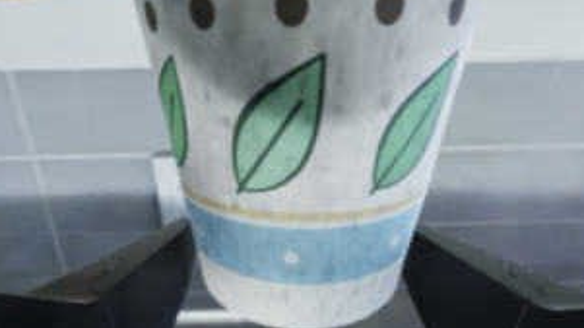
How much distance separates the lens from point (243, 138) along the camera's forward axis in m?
0.06

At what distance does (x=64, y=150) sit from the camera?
398 millimetres

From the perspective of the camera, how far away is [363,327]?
1.705ft

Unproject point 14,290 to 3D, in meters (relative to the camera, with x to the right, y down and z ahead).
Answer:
(-0.398, 0.181, 0.446)

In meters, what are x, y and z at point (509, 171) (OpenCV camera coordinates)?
(0.273, 0.014, 0.462)

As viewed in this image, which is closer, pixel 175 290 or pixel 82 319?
pixel 82 319

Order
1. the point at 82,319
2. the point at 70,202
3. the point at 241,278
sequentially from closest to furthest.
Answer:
the point at 82,319, the point at 241,278, the point at 70,202

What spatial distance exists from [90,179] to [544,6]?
1.781 feet

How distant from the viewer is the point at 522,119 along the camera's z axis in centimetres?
44.3

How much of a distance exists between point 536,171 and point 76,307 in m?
0.54

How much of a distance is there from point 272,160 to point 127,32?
1.204ft

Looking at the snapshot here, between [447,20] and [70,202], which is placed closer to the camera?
[447,20]

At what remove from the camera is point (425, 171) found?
0.08 m

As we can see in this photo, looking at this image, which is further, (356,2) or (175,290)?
(175,290)

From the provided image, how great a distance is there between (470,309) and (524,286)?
0.01m

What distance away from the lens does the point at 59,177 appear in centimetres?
40.7

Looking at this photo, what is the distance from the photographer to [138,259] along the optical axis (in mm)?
72

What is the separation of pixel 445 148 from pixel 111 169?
413mm

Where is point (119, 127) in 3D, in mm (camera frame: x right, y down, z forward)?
(-206, -41, 397)

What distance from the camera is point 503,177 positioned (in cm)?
46.4

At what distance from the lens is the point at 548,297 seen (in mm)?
63

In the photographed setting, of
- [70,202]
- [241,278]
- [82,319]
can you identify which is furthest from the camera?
[70,202]

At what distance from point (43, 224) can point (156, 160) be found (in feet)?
0.60
